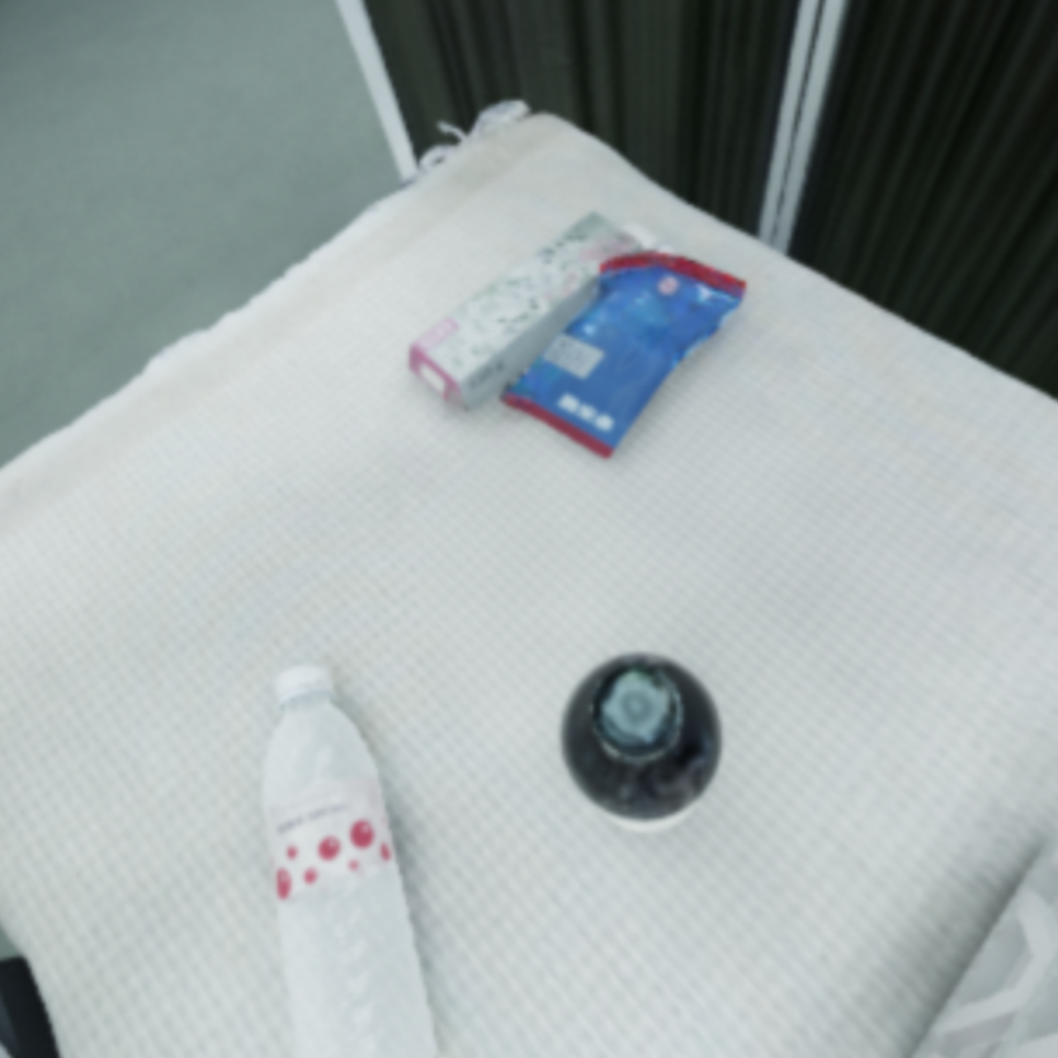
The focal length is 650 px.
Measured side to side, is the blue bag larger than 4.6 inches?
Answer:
No.
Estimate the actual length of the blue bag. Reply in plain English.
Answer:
Estimated 7 inches.
